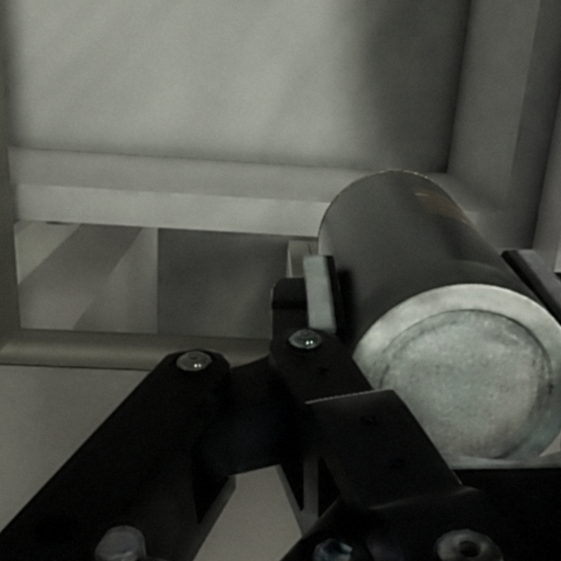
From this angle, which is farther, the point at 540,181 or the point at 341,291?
the point at 540,181

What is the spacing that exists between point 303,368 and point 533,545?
4.5 cm

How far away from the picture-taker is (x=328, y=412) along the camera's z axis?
0.320 ft

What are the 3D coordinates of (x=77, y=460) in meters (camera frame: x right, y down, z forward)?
(-0.027, 0.024, 0.097)

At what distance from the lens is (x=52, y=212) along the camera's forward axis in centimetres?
34.2

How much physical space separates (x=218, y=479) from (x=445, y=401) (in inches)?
1.63

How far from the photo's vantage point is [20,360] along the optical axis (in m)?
0.288

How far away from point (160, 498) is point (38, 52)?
39.1 centimetres

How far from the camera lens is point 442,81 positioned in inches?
17.42

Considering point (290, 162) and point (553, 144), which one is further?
point (290, 162)

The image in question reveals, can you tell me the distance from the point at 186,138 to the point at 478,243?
32.6 cm

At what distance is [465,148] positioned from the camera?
1.381ft

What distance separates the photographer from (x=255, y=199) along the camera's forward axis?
0.342m

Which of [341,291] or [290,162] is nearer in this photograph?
[341,291]

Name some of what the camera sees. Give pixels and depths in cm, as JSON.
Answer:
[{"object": "small dark shaker", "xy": [418, 214], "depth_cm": 16.2}]

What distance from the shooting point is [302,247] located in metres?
0.687

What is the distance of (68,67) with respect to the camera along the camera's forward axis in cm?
43.7

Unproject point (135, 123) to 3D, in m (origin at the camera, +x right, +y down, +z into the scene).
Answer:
(-0.085, -0.091, 0.447)
